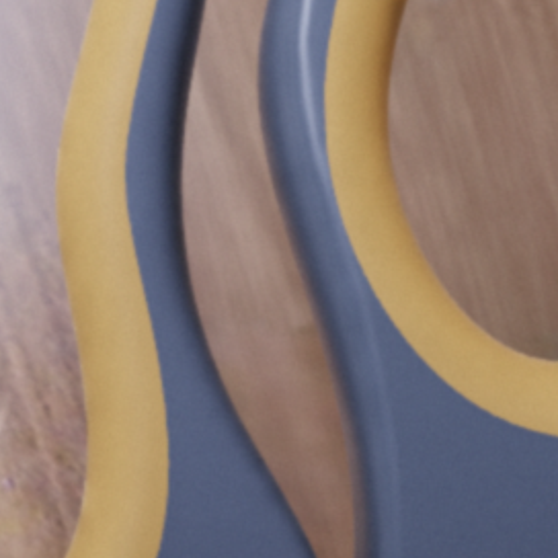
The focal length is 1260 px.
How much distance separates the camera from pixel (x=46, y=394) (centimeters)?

Pixel (x=46, y=394) sits about 22.0 cm away.

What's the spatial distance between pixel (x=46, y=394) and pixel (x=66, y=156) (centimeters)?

They're about 15.1 cm apart.

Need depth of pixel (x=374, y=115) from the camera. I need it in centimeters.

I'd say 7.4 cm.

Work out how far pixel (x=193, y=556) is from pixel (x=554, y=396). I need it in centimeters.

That's roughly 2.2 cm.

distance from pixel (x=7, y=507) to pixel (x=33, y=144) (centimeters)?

It comes to 6.4 cm.

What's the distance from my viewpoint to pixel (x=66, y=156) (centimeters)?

That's 7.4 cm.

